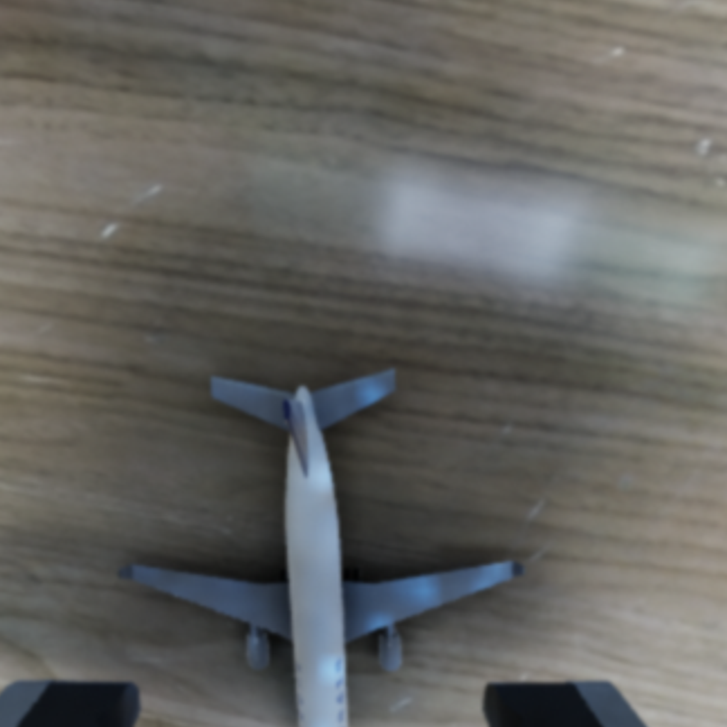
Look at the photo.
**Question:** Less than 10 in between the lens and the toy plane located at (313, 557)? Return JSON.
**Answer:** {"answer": true}

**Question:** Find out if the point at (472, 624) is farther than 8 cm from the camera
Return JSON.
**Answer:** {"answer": true}

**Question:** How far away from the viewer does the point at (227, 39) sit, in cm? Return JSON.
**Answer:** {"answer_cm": 15.9}

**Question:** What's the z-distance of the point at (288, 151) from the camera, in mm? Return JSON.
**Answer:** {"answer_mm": 161}

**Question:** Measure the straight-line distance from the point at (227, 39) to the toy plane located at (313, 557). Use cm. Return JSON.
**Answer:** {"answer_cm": 14.5}

